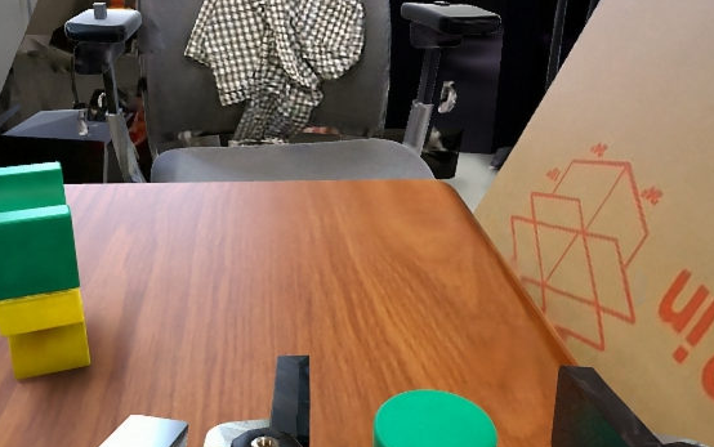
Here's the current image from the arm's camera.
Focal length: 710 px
Depth to the yellow flat building block located at (x=57, y=314), please.
(1) 14.8 cm (2) 25.8 cm
=> 2
What's the depth to the green arch block located at (x=36, y=219)?
(1) 24.2 cm (2) 11.1 cm (3) 5.1 cm
=> 1
farther from camera: the spot at (x=697, y=17) or the grey chair located at (x=250, y=12)?
(1) the grey chair located at (x=250, y=12) (2) the spot at (x=697, y=17)
=> 1
quick q: the spot at (x=130, y=242) under 30 cm from the cam?
(1) Yes (2) No
=> 2
How far away from the viewer does the spot at (x=183, y=433) sit?
(1) 24.2 cm (2) 51.6 cm (3) 11.3 cm
=> 3
I'd like the distance from the camera to the spot at (x=271, y=379).
(1) 289.7 cm (2) 134.2 cm (3) 28.8 cm (4) 62.2 cm
=> 3
Need depth of the spot at (x=629, y=358) from the camera.
(1) 22.7 cm (2) 34.5 cm
=> 2
Which is nearest the camera out of the spot at (x=212, y=132) and the spot at (x=663, y=345)?
(1) the spot at (x=663, y=345) (2) the spot at (x=212, y=132)
=> 1
